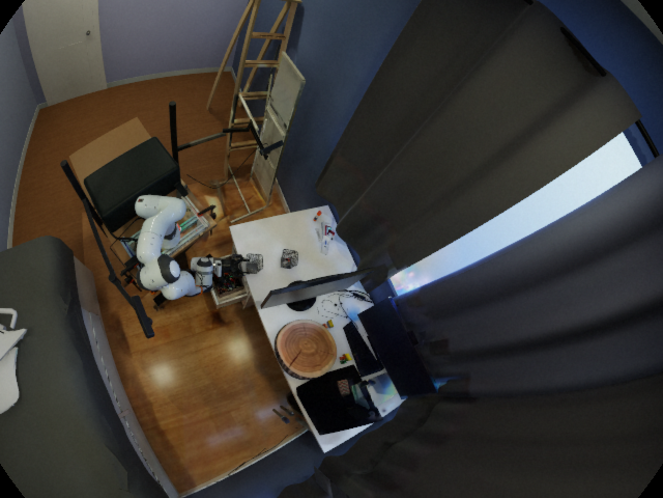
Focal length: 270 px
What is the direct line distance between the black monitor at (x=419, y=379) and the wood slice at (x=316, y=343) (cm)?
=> 64
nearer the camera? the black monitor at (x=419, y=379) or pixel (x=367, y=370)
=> black monitor at (x=419, y=379)
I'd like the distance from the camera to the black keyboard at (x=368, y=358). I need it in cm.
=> 165
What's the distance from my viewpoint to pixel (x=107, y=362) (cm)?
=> 140
